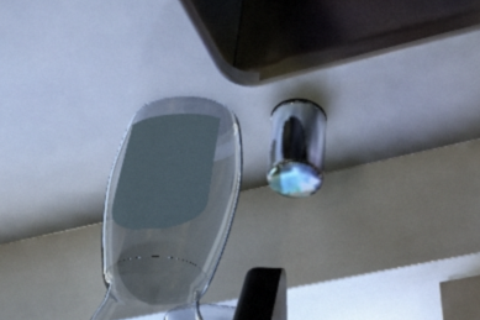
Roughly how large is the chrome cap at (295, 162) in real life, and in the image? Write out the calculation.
Physical span: about 7.1 cm
Edge pixels: (294, 198), (299, 98)
Span in the image = sqrt((299 - 294)^2 + (198 - 98)^2) = 100 px
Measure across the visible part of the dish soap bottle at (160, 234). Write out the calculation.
Physical span: about 7.9 cm
Edge pixels: (102, 223), (224, 247)
Span in the image = sqrt((224 - 102)^2 + (247 - 223)^2) = 124 px
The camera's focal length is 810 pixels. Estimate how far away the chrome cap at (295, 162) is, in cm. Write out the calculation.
Distance from the camera = focal length * physical span / span in the image = 810 * 7.1 / 100 = 57.5 cm
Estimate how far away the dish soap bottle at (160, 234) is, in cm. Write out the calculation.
Distance from the camera = focal length * physical span / span in the image = 810 * 7.9 / 124 = 51.6 cm
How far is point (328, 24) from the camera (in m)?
0.580
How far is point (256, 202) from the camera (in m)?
0.633
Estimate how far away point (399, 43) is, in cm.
54.0
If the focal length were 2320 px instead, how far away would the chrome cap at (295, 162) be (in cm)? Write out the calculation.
Distance from the camera = focal length * physical span / span in the image = 2320 * 7.1 / 100 = 164.7 cm
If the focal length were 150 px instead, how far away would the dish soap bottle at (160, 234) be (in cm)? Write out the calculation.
Distance from the camera = focal length * physical span / span in the image = 150 * 7.9 / 124 = 9.6 cm
